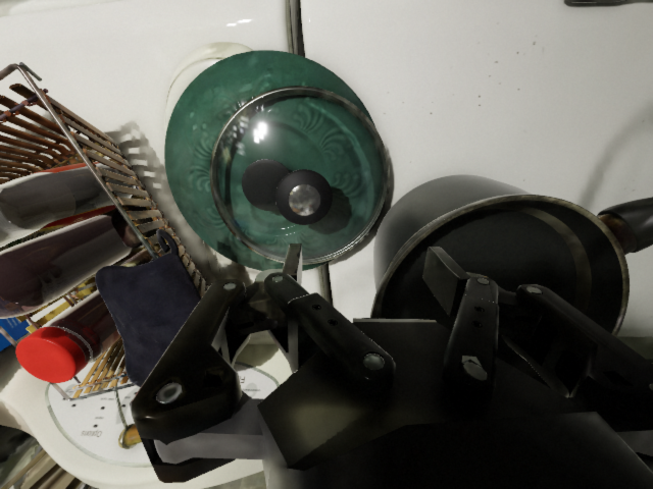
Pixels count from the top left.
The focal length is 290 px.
* **estimated width of the glass lid at (x=295, y=184):** 18.6 cm.
